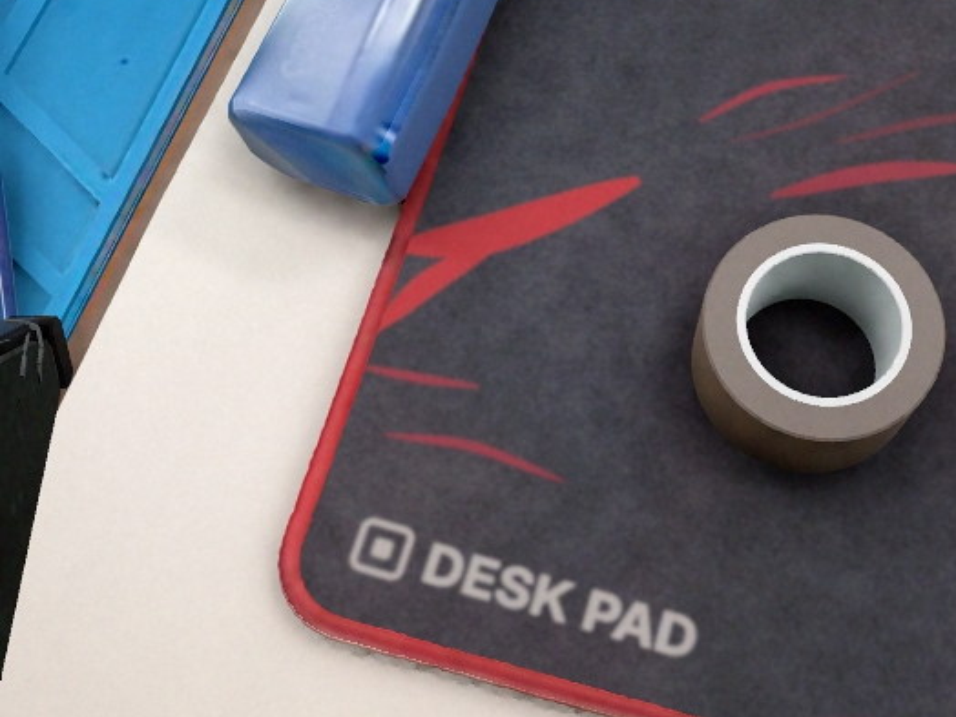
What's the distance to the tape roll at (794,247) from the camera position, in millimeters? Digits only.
274
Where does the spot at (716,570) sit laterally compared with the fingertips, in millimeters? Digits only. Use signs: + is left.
-31
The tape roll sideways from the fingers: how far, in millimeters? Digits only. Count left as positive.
-48
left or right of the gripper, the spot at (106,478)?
left
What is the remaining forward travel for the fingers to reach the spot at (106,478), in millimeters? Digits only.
138
